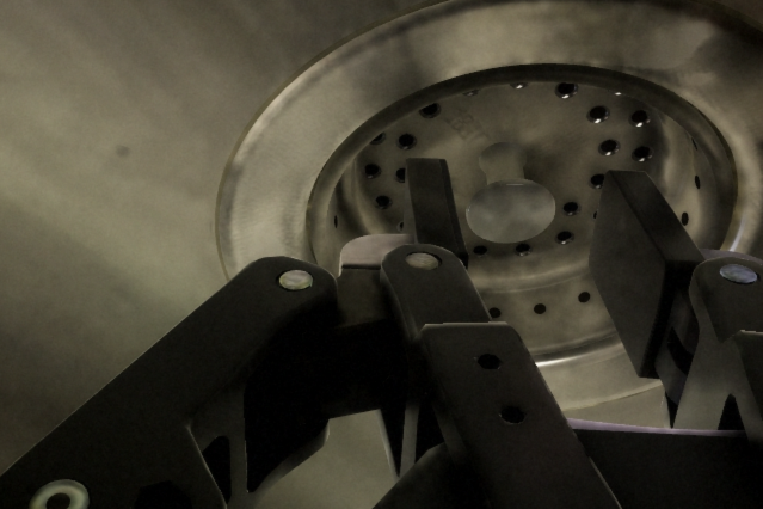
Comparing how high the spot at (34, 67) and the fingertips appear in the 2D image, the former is higher.
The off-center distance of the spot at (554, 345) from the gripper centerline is 1.6 centimeters to the right.
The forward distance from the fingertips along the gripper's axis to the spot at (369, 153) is 2.6 centimeters.
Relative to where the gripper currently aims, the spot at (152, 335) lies 7.5 centimeters to the left and 3.6 centimeters down.
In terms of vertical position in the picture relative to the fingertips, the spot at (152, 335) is further down.
